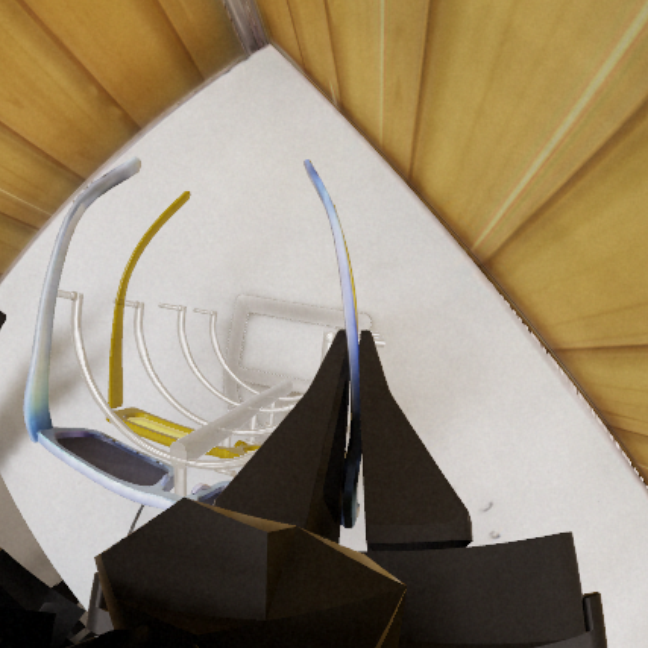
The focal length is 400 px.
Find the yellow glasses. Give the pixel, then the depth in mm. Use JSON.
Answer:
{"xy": [143, 422], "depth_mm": 231}

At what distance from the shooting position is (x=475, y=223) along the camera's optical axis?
1.047ft

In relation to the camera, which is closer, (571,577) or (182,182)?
(571,577)

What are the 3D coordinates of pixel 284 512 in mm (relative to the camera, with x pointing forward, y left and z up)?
(70, 8, -36)

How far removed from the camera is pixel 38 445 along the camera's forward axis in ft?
1.429

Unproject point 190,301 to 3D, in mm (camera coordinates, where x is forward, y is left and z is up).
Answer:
(412, 144, 21)

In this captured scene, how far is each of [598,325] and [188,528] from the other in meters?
0.305

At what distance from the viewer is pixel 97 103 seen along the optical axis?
1.331 feet

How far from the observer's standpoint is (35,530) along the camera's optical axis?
1.418 ft

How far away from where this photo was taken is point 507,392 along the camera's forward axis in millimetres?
358

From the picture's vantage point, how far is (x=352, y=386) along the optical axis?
0.127 m

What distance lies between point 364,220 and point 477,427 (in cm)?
23.5

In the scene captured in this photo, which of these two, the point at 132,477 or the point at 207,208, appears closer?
the point at 132,477

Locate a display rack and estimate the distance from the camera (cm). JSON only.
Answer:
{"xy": [182, 456], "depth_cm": 16.0}

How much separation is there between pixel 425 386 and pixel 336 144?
270 millimetres

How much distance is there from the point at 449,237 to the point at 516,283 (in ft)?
0.279

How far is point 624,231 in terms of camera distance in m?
0.154

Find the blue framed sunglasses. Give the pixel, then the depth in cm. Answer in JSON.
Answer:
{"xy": [103, 457], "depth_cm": 16.2}

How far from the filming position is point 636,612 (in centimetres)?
30.7

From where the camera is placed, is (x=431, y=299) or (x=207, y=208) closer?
(x=431, y=299)
